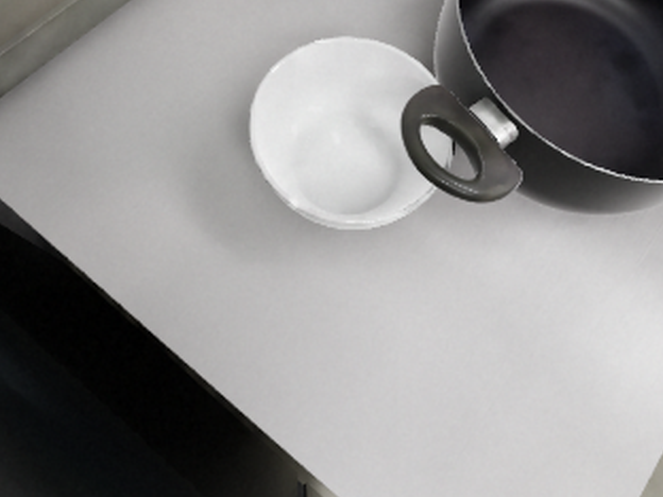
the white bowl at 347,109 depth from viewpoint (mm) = 432
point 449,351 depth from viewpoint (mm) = 409
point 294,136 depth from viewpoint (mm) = 424
